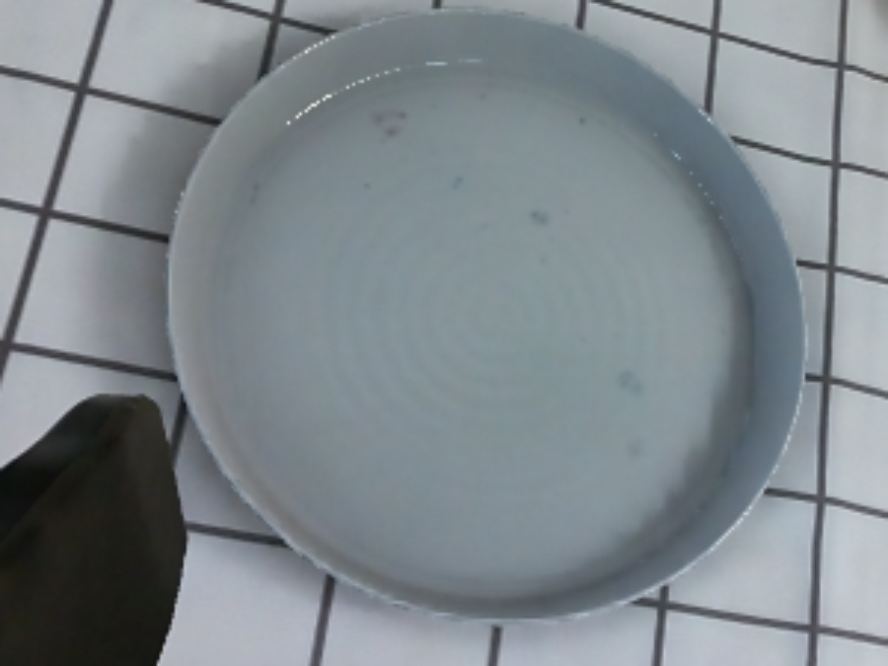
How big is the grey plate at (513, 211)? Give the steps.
Physical size ≈ 18.7 cm
Opposite edges: (254, 85), (716, 547)
Size in pixels = √((716 - 254)² + (547 - 85)²) = 653 px
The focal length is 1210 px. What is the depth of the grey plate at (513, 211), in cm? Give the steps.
Depth = focal length × physical size / size in pixels = 1210 × 18.7 / 653 = 34.7 cm
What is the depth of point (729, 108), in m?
0.412
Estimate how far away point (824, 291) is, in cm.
39.9
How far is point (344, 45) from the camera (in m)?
0.357
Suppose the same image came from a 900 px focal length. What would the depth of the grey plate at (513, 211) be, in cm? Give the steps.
Depth = focal length × physical size / size in pixels = 900 × 18.7 / 653 = 25.8 cm
